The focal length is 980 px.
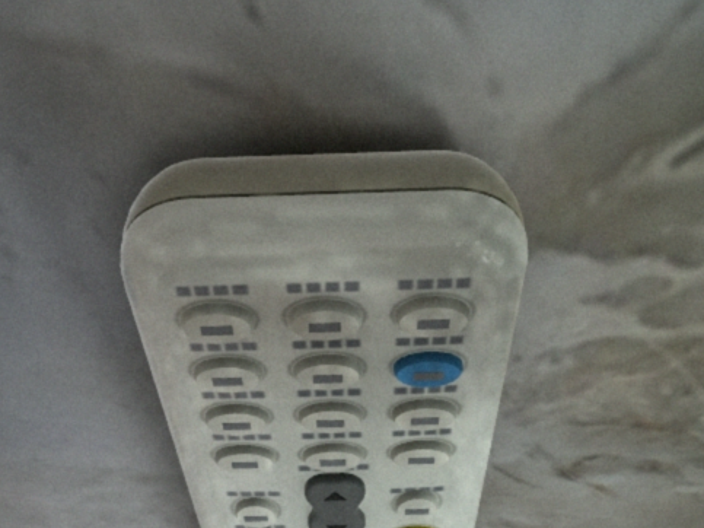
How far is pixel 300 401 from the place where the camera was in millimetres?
129

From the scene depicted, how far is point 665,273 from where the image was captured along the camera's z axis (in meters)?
0.149

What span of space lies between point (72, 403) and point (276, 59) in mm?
85

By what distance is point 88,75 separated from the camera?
118 mm

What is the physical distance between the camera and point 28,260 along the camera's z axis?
143mm

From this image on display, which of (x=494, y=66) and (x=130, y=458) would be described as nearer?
(x=494, y=66)

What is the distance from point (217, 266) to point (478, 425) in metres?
0.048

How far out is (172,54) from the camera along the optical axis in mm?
116

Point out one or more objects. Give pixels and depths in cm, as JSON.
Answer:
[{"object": "remote control", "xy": [386, 331], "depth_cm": 11.7}]

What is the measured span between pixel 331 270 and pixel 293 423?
0.106 feet

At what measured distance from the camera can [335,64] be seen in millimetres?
118

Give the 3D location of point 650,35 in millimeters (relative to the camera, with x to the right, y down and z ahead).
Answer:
(34, -26, 116)

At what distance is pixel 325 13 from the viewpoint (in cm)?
11.2

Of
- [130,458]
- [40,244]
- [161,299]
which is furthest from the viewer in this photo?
[130,458]

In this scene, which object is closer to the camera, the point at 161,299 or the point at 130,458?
the point at 161,299

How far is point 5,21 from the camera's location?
4.40 inches

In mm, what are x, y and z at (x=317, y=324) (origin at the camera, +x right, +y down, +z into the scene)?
(-4, 7, 113)

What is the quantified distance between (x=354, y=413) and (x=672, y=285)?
0.055 metres
